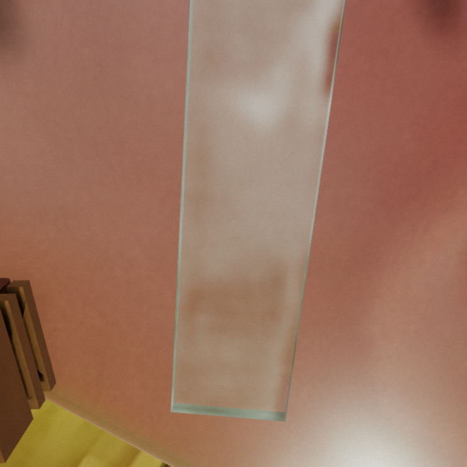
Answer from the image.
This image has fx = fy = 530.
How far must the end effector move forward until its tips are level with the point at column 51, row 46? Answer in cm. About 4.3 centimeters.
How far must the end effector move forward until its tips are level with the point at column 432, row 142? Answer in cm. About 4.3 centimeters.
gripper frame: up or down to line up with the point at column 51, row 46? Go up.
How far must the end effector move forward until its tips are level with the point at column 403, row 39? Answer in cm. About 4.4 centimeters.
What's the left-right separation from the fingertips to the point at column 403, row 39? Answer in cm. 2.1 centimeters to the right, roughly.
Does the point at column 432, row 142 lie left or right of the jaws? Right for the point at column 432, row 142.
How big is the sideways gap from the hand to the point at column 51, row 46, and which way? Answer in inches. Around 1.7 inches to the left.
